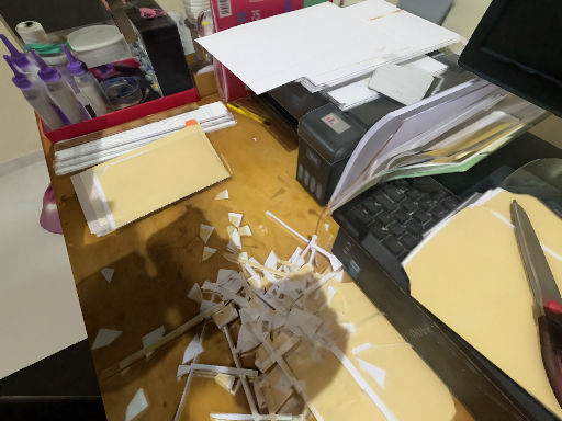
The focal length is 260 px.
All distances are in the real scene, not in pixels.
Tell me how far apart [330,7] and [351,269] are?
537 millimetres

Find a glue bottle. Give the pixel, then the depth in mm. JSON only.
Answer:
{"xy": [54, 114], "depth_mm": 516}

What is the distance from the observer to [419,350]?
1.067ft

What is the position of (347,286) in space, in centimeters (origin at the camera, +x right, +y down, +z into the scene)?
(9.6, 11.1, 38.2)

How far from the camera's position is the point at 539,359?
215mm

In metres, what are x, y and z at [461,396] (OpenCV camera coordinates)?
(0.203, 0.209, 0.296)

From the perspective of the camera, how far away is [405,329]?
1.085ft

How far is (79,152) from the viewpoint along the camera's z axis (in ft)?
1.73

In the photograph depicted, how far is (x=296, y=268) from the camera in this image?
0.40m

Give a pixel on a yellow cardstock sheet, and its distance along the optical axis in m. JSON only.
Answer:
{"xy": [119, 196], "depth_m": 0.460}

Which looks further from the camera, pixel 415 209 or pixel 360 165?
pixel 360 165

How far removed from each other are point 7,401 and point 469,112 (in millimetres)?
605

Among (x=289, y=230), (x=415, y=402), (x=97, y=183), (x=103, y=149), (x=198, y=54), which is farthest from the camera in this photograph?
(x=198, y=54)

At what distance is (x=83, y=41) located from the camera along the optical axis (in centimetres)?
155.7

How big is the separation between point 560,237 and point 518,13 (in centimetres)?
23.5

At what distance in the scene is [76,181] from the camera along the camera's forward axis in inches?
19.04

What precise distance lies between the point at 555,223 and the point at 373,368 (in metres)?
0.26

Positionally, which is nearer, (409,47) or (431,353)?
(431,353)

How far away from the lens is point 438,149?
0.916ft
